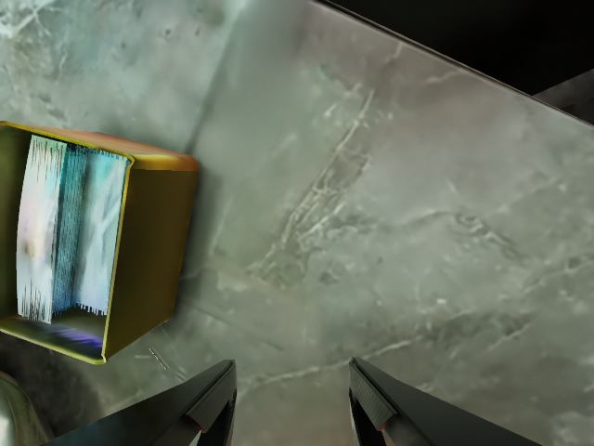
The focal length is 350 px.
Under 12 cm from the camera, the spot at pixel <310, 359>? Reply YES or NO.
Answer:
NO.
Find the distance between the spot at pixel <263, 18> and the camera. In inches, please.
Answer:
7.7 in.
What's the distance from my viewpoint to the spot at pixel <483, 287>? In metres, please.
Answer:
0.194 m.
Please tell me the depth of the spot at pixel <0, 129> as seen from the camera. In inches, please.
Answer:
6.7 in.
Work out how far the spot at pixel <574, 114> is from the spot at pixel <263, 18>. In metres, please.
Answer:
0.371 m.
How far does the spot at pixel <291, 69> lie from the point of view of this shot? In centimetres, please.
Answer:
19.6 cm.
